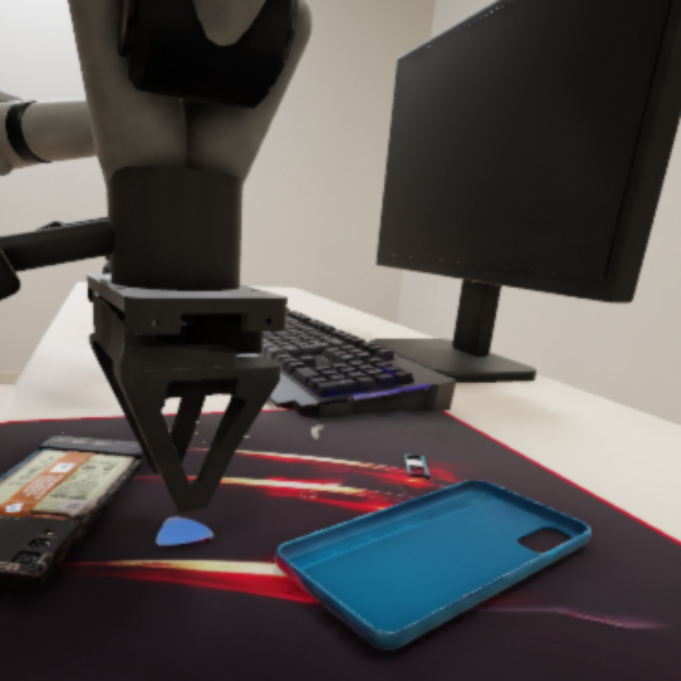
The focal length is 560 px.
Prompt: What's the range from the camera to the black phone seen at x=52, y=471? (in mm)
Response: 311 mm

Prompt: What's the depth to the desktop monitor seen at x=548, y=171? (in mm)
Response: 625 mm

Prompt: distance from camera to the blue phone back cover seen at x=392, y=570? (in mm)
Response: 259 mm

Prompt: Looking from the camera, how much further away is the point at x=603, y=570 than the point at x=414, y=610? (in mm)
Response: 55 mm

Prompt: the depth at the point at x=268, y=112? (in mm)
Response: 234 mm

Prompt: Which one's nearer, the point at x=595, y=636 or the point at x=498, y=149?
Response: the point at x=595, y=636

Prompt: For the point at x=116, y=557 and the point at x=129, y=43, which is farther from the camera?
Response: the point at x=116, y=557

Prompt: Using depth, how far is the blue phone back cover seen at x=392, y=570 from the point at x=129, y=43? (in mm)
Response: 236 mm

